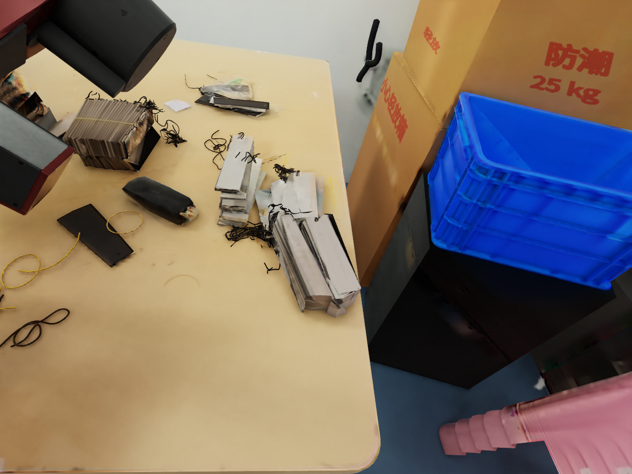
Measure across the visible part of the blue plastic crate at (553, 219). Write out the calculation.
Physical size ≈ 36.8 cm
Opposite edges: (518, 268), (555, 112)
Size in pixels = sqrt((555 - 518)^2 + (268 - 112)^2) = 160 px
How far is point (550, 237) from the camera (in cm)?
62.3
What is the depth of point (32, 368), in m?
0.334
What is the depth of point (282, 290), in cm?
43.8
